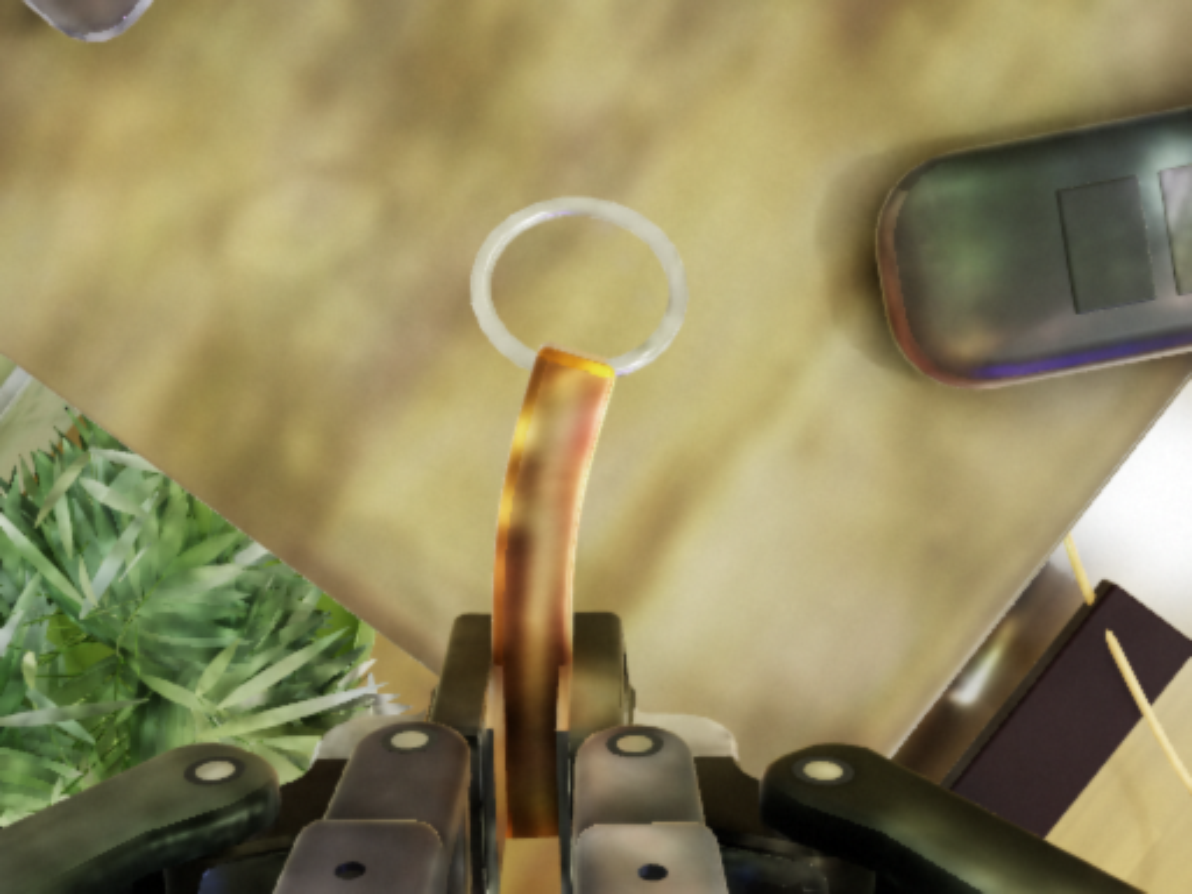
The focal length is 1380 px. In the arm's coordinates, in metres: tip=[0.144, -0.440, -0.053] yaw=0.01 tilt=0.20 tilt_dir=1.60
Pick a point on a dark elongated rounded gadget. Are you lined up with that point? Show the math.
Dark elongated rounded gadget: at (1118, 252)
Where the gripper would land: (550, 624)
Error right in the image: about 0.084 m
Error up in the image: about 0.058 m
Image right, in the arm's axes = (cos(yaw), sin(yaw)) = (cos(0.01), sin(0.01)) = (1.000, 0.010)
Image up, in the arm's axes = (-sin(yaw), cos(yaw)) = (-0.010, 1.000)
Move = error right * image right + error up * image up = 0.084 * (1.000, 0.010) + 0.058 * (-0.010, 1.000) = (0.083, 0.059) m
New position = tip + move = (0.144, -0.440) + (0.083, 0.059) = (0.227, -0.381) m
Distance to move = sqrt(0.083^2 + 0.059^2) = 0.102 m
Lined up (within 0.02 m)? 0.102 >= 0.02, so no
